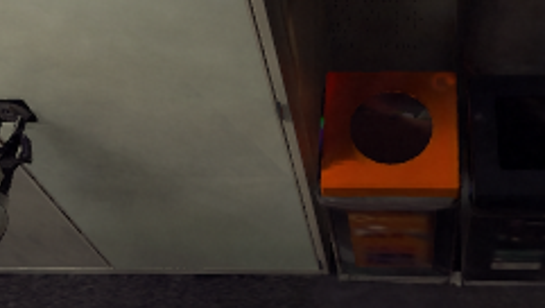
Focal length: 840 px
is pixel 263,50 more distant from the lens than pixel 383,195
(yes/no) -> no
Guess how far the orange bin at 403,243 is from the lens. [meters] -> Close to 2.23 m.
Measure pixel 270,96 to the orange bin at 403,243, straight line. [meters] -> Approximately 0.76 m.
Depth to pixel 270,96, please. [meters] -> About 1.66 m.
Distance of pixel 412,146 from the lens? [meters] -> About 2.37 m from the camera.
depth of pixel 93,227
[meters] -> Estimated at 2.35 m.
